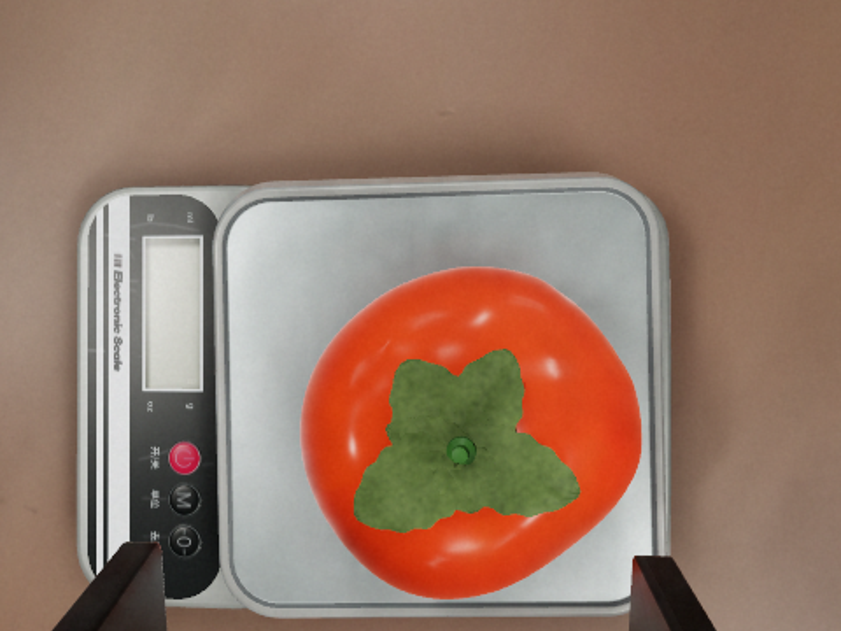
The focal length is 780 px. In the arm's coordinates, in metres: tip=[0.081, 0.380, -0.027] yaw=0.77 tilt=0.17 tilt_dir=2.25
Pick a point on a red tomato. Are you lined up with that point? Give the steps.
Red tomato: at (430, 433)
Spot straight below the gripper: (401, 531)
Offset right in the picture ≈ 0.007 m
Offset up in the picture ≈ 0.023 m
Picture right, in the arm's axes = (cos(yaw), sin(yaw)) = (cos(0.77), sin(0.77)) = (0.718, 0.696)
Picture up, in the arm's axes = (-sin(yaw), cos(yaw)) = (-0.696, 0.718)
Move = offset right × picture right + offset up × picture up = 0.007 × (0.718, 0.696) + 0.023 × (-0.696, 0.718) = (-0.011, 0.021) m
Target = tip + move = (0.081, 0.380) + (-0.011, 0.021) = (0.070, 0.401) m
Distance to move = √((-0.011)² + 0.021²) = 0.024 m
Lined up (within 0.02 m)? 0.024 ≥ 0.02, so no
